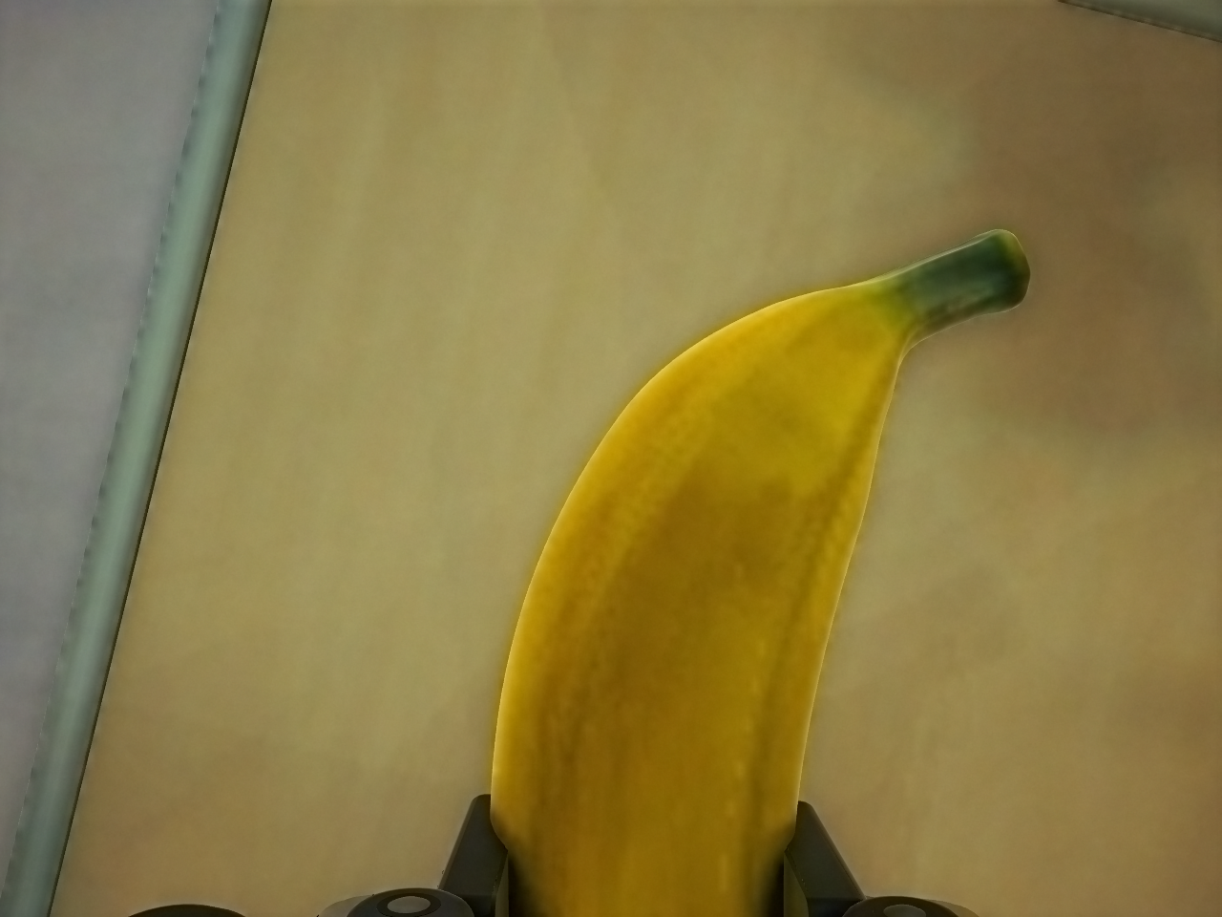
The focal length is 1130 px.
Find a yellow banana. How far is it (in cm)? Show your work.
Location: (749, 426)
Edges: (567, 498), (837, 604)
Span in the image = sqrt((837 - 567)**2 + (604 - 498)**2) = 290 px
Actual span ~ 3.4 cm
Distance from the camera = focal length * actual span / span in the image = 1130 * 3.4 / 290 = 13.2 cm
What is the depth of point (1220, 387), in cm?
19.9
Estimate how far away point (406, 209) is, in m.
0.197
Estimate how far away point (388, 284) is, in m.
0.197
